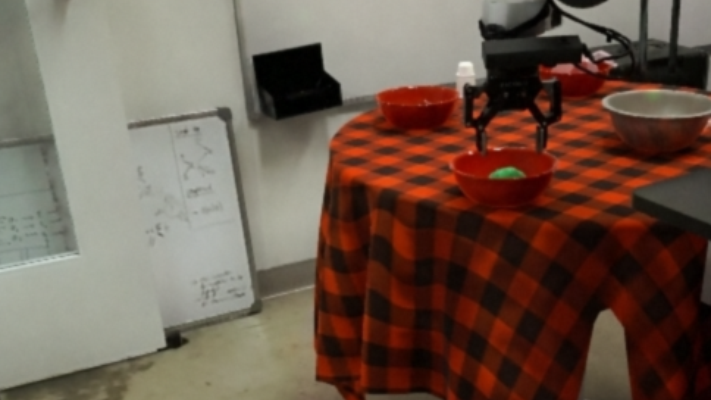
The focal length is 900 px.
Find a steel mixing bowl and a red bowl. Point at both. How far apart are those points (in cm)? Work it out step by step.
Steel mixing bowl: at (660, 131), depth ~ 147.8 cm
Red bowl: at (506, 194), depth ~ 127.4 cm
Offset in the image plane ~ 30.4 cm
Depth offset = 147.8 - 127.4 = 20.4 cm
Total distance = sqrt(offset in the image plane**2 + depth offset**2) = sqrt(30.4**2 + 20.4**2) = 36.6 cm
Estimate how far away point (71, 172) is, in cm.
219.5
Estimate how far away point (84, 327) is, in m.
2.36
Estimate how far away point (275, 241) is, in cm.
273.8
